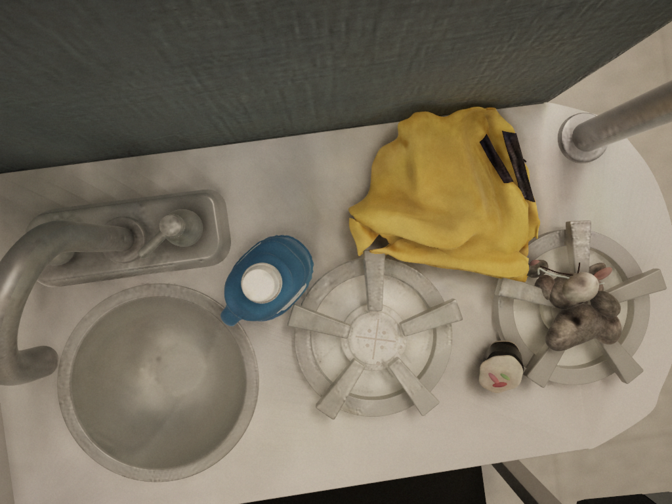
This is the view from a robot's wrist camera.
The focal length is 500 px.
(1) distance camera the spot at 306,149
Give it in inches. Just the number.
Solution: 16.3
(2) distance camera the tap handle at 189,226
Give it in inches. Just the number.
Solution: 14.5
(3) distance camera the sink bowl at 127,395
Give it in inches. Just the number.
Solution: 17.8
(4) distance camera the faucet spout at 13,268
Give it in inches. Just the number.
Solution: 9.8
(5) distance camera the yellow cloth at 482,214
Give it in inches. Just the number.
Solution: 14.5
